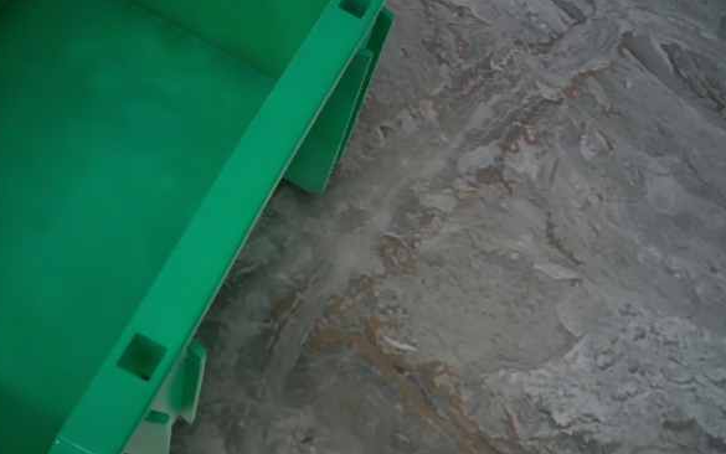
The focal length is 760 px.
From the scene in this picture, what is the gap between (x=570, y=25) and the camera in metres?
0.286

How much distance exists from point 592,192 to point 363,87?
0.100 m

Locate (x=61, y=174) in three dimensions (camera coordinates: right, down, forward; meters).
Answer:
(-0.086, -0.015, 0.216)

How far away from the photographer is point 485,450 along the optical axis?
0.696 ft

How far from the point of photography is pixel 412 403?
213 mm

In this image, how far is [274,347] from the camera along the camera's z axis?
0.694 feet

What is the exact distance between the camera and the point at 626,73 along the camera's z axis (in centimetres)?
28.2

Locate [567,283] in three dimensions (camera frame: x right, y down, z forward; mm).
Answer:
(65, 18, 240)

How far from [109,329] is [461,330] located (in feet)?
0.326

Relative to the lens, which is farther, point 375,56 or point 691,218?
point 691,218

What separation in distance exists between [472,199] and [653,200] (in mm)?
66

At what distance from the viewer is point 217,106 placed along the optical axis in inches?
9.31

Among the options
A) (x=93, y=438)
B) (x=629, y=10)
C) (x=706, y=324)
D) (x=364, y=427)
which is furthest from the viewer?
(x=629, y=10)

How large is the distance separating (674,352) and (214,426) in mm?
142

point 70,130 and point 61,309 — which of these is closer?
point 61,309

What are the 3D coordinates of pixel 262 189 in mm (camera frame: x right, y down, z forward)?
(-19, -7, 143)

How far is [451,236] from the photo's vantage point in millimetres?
238

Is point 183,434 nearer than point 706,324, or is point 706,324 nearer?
point 183,434

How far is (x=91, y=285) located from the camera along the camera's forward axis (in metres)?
0.205

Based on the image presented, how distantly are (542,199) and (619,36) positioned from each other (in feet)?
0.272

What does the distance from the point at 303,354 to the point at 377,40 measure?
8.8 cm

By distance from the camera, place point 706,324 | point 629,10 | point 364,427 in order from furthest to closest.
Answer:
point 629,10, point 706,324, point 364,427

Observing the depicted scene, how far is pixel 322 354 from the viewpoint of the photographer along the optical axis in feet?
0.701
